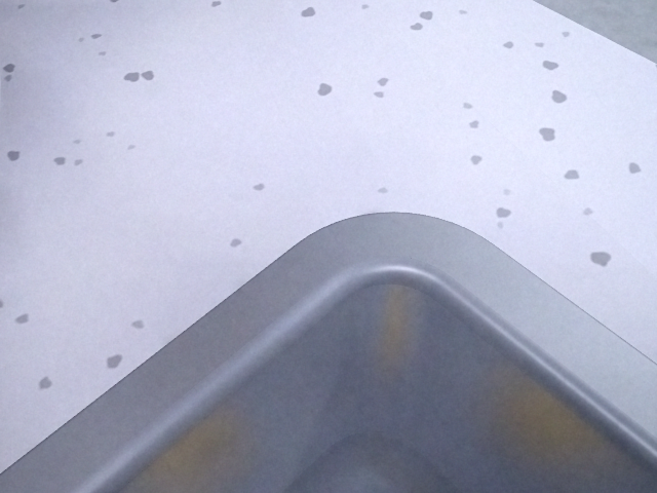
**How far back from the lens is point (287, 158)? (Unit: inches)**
about 5.8in

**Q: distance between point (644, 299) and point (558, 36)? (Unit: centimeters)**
about 7.5cm

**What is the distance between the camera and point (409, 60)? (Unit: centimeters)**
about 16.5cm

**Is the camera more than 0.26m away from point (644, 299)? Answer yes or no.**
no

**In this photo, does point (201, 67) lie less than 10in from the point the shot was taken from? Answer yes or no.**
yes

